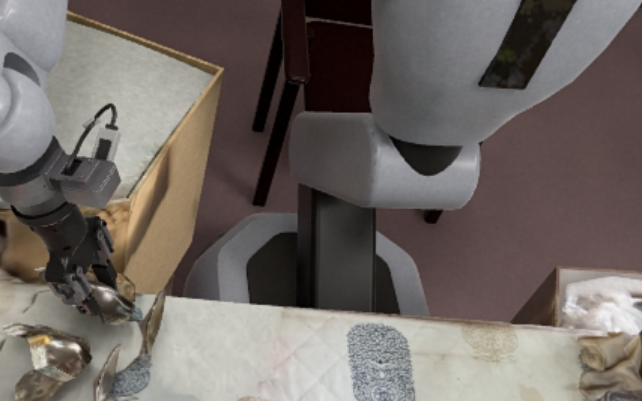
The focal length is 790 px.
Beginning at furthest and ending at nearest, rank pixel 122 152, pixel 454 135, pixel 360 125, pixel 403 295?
pixel 403 295, pixel 360 125, pixel 454 135, pixel 122 152

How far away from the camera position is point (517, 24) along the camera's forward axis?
85.2 cm

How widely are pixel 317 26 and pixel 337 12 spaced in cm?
6.4

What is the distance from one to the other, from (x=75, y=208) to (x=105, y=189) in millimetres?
90

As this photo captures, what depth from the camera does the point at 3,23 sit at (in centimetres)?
68.5

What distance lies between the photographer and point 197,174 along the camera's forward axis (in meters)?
1.242

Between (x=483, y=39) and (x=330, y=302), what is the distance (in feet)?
2.394

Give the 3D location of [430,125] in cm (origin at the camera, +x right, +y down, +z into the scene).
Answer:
(14.2, -9.8, 103.0)

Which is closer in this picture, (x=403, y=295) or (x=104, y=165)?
(x=104, y=165)

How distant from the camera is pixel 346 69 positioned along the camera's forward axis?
1880 mm

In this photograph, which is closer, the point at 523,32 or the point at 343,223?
the point at 523,32

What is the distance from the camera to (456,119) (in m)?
1.014

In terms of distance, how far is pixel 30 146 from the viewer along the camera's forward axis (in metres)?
0.687

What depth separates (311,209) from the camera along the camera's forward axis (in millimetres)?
1483

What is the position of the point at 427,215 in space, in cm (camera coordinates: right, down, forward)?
(29.3, 4.1, 218.4)

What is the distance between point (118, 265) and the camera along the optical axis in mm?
1026

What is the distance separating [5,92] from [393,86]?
1.582 ft

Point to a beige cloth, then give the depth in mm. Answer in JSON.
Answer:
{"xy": [615, 361], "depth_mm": 1109}
